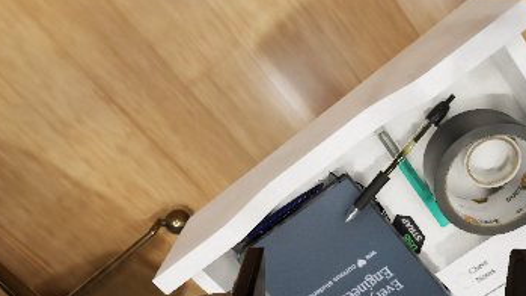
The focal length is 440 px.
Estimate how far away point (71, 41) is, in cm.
84.6
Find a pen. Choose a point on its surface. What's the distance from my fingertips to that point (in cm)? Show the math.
Where the fingertips would meet: at (381, 256), depth ≈ 16.8 cm
Pen: at (379, 181), depth ≈ 37.3 cm
Forward = object depth − fingertip depth = 37.3 − 16.8 = 20.5 cm
Right of the fingertips ≈ 2.6 cm
Down from the fingertips ≈ -2.1 cm
Straight-line distance = √(forward² + right² + down²) = √(20.5² + 2.6² + (-2.1)²) = 20.8 cm
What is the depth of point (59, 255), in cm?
102.1
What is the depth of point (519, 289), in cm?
14.8
